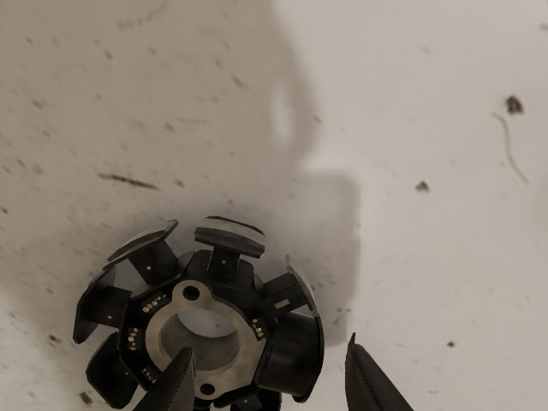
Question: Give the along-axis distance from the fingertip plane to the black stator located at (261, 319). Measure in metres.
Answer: 0.008 metres

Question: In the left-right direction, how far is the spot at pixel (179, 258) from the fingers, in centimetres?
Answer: 3.4 centimetres to the left

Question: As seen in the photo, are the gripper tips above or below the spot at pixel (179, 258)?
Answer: below

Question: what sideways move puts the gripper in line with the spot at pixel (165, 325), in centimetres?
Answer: 4.0 centimetres to the left

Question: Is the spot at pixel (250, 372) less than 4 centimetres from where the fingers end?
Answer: yes

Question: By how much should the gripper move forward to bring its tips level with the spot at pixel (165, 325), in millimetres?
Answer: 15 millimetres

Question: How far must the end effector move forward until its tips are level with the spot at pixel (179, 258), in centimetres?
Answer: 2.6 centimetres

